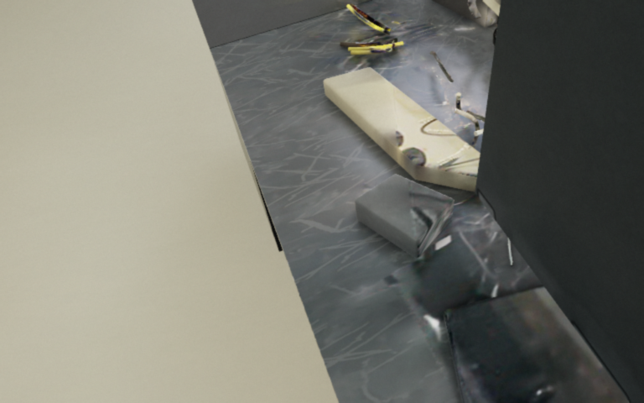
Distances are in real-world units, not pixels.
The point at (599, 382) lies at a distance from the point at (573, 96) of about 28.3cm.
The depth at the point at (581, 142) is 36.7cm.
Measured from the camera, the point at (586, 40) is 33.0cm away.
The small grey block at (407, 219) and the point at (581, 142) are 26.3cm apart.
From the point at (586, 40) to the cream power strip at (453, 167) it is 33.9cm.
